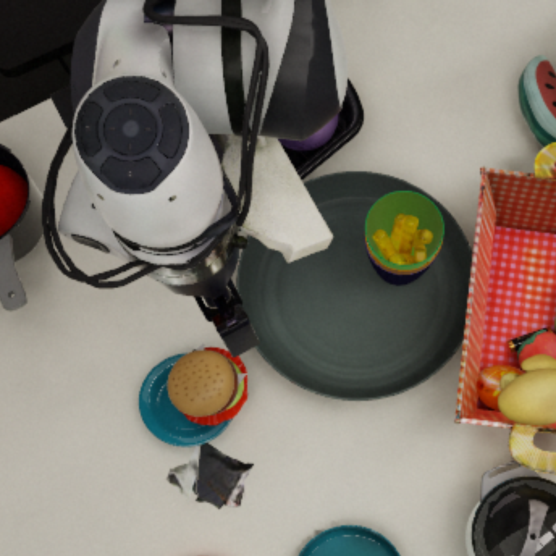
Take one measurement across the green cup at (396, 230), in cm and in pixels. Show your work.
Physical size ~ 7.8 cm
Endpoints: (365, 230), (444, 230)
Apparent size = 444 - 365 = 79 px
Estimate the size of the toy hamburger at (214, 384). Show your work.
Physical size ~ 8.0 cm
Endpoints: (166, 384), (246, 384)
Apparent size = 246 - 166 = 80 px
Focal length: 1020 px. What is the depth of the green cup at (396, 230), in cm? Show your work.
Depth = focal length * physical size / apparent size = 1020 * 7.8 / 79 = 100.7 cm
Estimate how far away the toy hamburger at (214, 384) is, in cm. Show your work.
Depth = focal length * physical size / apparent size = 1020 * 8.0 / 80 = 102.0 cm
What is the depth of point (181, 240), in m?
0.687
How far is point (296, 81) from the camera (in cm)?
67.3
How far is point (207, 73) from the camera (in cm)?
67.1
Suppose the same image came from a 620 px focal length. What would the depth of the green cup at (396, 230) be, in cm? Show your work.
Depth = focal length * physical size / apparent size = 620 * 7.8 / 79 = 61.2 cm
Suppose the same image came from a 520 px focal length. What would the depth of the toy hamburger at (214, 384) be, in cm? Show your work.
Depth = focal length * physical size / apparent size = 520 * 8.0 / 80 = 52.0 cm
